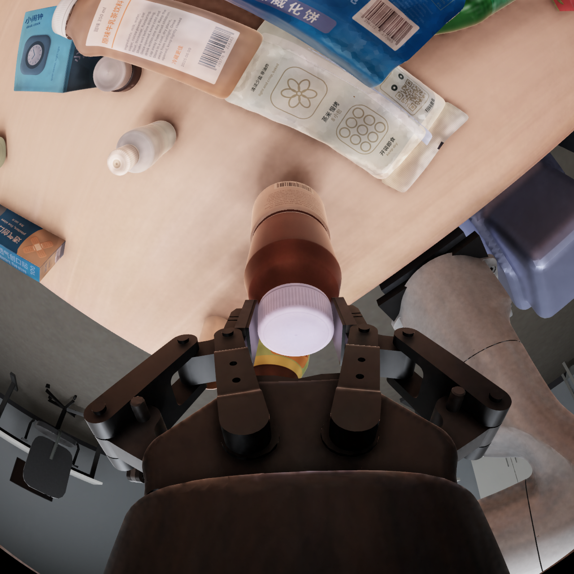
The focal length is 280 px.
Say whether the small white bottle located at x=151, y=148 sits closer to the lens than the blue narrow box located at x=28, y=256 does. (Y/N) Y
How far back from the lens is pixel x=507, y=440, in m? 0.170 m
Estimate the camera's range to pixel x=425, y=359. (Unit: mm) 91 mm
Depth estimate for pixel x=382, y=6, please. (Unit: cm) 11.0 cm
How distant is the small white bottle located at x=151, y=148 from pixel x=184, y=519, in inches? 9.5 in
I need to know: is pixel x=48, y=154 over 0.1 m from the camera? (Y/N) Y
